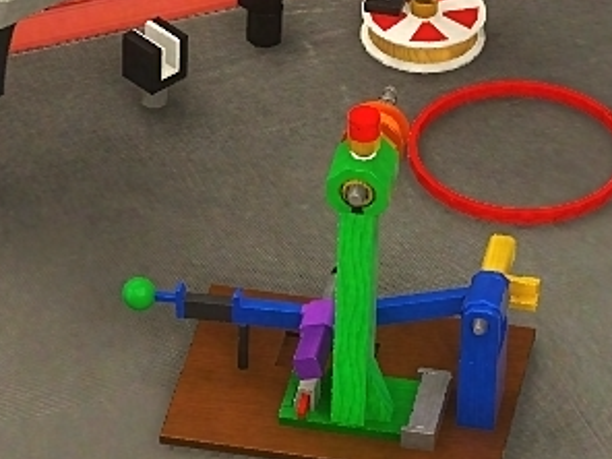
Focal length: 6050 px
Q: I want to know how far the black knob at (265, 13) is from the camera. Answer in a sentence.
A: Its depth is about 3.48 m.
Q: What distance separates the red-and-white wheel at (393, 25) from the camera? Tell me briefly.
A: Maybe 3.48 m.
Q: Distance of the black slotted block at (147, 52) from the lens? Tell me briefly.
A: Somewhere near 3.41 m.
